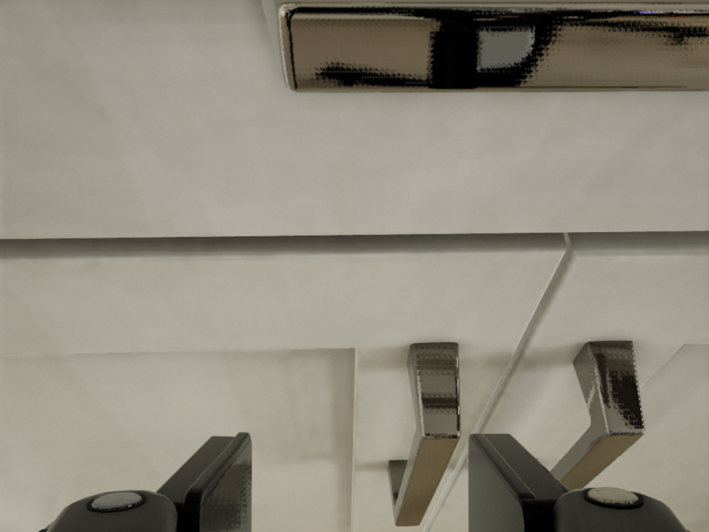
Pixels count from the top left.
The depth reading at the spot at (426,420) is 0.198 metres.
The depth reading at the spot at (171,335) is 0.199 metres.
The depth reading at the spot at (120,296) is 0.178 metres.
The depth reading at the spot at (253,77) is 0.114 metres.
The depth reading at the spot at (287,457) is 0.331 metres.
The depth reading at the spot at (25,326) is 0.191 metres.
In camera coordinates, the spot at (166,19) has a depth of 0.103 metres.
